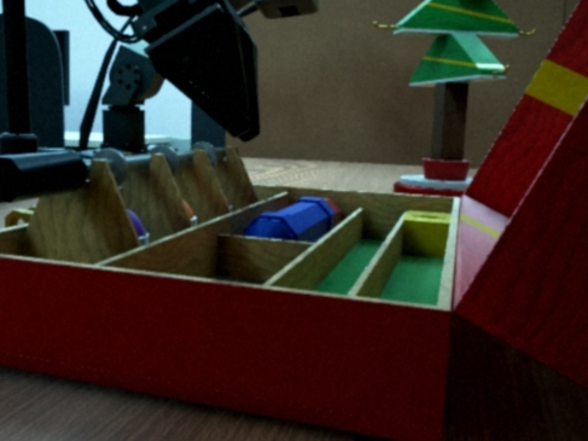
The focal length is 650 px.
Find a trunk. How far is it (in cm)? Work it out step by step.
Location: (454, 121)
Opposite edges: (433, 120), (465, 122)
Size in the image = sqrt((465 - 433)**2 + (122 - 120)**2) = 32 px
Real size ~ 3.4 cm
Depth = focal length * real size / size in the image = 650 * 3.4 / 32 = 69.1 cm
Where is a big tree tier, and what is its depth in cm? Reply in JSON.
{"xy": [453, 52], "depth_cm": 67.7}
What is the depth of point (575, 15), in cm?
41.2
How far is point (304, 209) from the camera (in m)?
0.40
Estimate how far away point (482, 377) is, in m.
0.24
